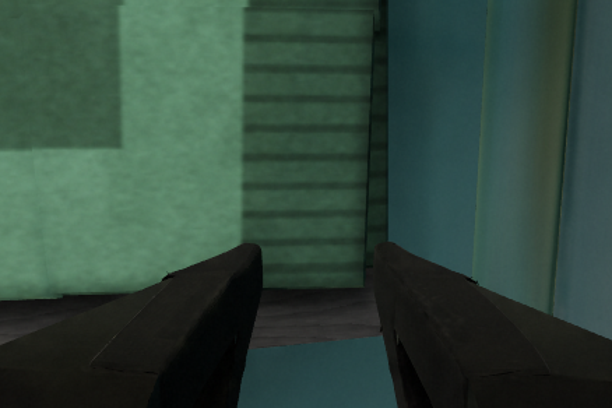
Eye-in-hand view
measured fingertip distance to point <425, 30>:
0.169 m
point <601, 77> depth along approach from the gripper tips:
0.156 m
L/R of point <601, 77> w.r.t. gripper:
right
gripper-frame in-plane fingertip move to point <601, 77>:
right 0.106 m, down 0.012 m
